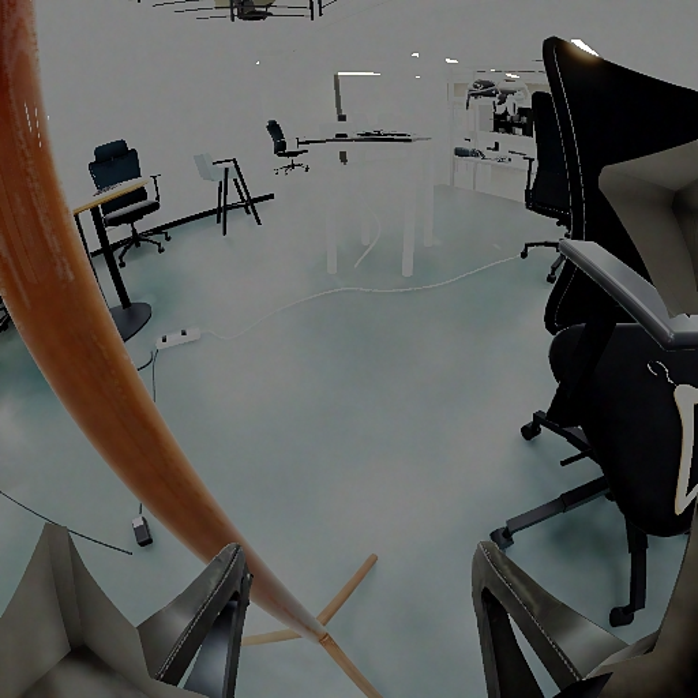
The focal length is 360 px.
[request] vertical offset, wrist-cam image, gripper line to the point at (97, 396)
Give it in centimeters. Leave out the unit. Positive means up.
[reply] +3.9
[request] lateral/vertical alignment correction for the brown wooden coat stand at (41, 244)
Give it in centimeters. Leave out the unit. Count right and up as positive.
[reply] -9.5, +9.5
[request] Before grasping the point at (679, 337), what lateral and vertical alignment move is needed (centimeters)? Leave out the unit. Positive means right and up.
[reply] +30.9, +1.9
[request] how far is the point at (180, 469) away from the gripper tips
Give it in centimeters. Leave out the unit.
[reply] 10.1
[request] Where does the point at (97, 396) sit, left or right, with respect to the gripper?
[reply] left
